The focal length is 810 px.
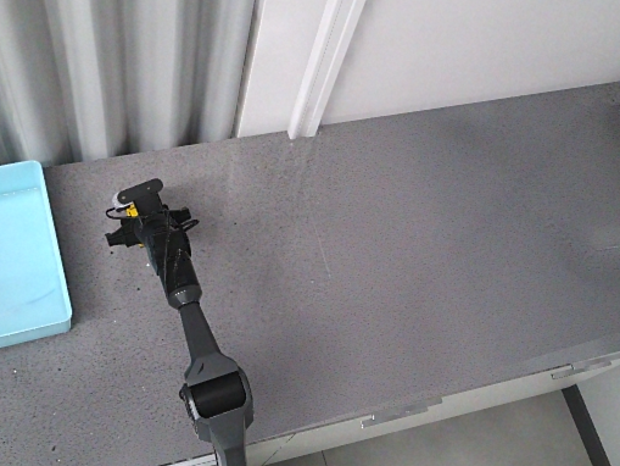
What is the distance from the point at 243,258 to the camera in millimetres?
1602

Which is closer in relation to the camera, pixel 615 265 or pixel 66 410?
pixel 66 410

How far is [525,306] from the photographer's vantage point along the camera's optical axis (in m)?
1.671

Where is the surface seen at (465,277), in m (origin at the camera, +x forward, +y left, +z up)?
(1.672, -0.323, -0.092)

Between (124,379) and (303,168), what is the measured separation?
0.565 m

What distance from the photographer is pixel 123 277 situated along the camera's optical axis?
1.545 meters

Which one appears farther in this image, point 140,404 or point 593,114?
point 593,114

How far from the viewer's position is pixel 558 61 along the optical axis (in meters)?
1.761

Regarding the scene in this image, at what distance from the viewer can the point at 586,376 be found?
7.319 ft

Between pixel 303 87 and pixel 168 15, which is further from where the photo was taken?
pixel 303 87

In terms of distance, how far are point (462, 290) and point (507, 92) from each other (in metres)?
0.496

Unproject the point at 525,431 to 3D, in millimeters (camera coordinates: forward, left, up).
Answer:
(2465, -656, -602)

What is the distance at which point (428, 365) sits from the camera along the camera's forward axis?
5.203ft

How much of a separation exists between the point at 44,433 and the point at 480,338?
84.6cm

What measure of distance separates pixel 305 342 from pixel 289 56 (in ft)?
1.772

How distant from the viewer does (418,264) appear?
5.461 ft

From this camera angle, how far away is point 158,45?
1.366 meters

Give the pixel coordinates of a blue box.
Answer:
[6,295]
